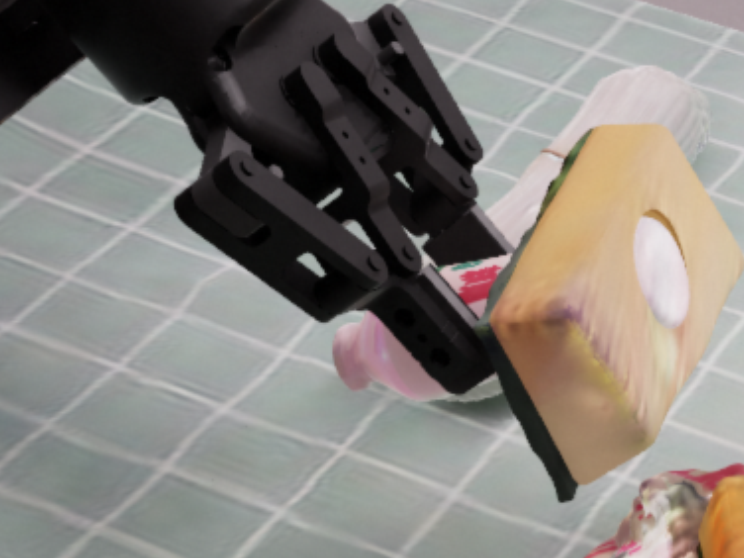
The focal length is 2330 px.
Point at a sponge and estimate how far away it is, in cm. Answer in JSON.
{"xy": [545, 347], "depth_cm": 65.2}
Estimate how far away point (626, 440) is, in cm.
67.3
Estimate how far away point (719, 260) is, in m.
0.735
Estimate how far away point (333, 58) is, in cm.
70.1
